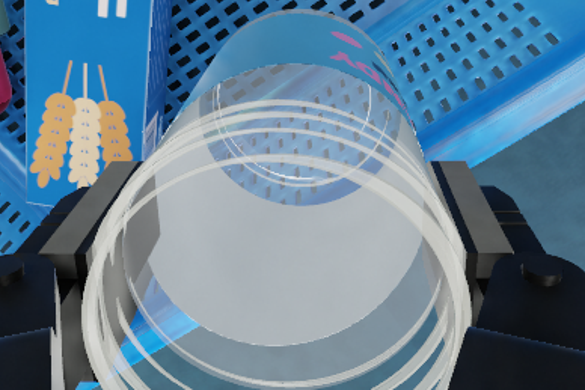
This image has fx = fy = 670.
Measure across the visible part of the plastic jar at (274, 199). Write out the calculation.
Actual size ≈ 4.4 cm
Edge pixels: (116, 199), (438, 199)
Size in pixels = 438 - 116 = 322 px
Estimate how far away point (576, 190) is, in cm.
36.8
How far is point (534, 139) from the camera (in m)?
0.356
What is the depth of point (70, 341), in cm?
9.1
